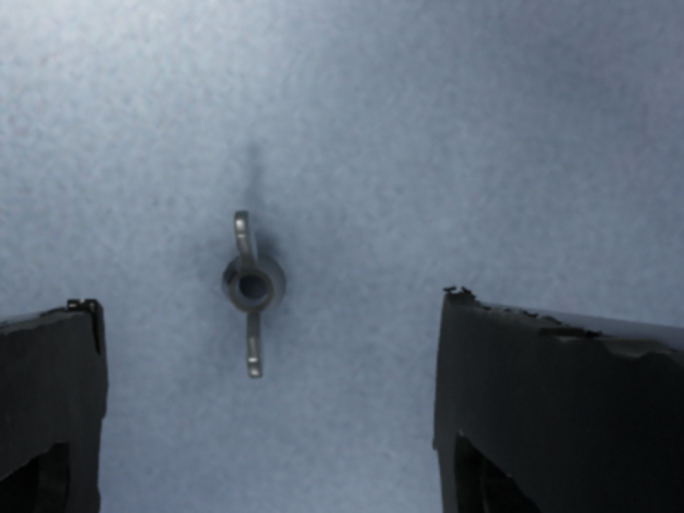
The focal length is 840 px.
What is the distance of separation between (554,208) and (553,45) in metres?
0.023

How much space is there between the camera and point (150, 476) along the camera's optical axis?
5.01 inches

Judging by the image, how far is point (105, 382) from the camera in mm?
78

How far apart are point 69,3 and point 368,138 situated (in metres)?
0.047

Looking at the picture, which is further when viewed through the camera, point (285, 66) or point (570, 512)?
point (285, 66)

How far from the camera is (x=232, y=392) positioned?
126 mm

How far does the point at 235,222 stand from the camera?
111 mm

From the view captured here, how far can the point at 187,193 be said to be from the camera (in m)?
0.121

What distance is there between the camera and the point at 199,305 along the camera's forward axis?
0.405 feet

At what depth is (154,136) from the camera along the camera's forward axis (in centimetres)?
12.0

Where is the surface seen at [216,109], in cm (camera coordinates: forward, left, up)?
(11.9, 1.8, 2.1)

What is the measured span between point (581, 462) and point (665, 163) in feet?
0.306

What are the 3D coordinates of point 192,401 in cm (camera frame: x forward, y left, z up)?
(12.6, 2.2, -2.2)

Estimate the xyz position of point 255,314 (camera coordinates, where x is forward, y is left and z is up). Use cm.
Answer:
(11.9, 1.2, -0.8)

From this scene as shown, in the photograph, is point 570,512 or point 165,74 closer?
point 570,512

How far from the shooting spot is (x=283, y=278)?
0.400ft

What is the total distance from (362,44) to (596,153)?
3.7 centimetres

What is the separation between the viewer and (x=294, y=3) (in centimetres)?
11.7

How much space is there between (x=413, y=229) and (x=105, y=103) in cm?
4.8

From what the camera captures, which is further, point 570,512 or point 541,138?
point 541,138
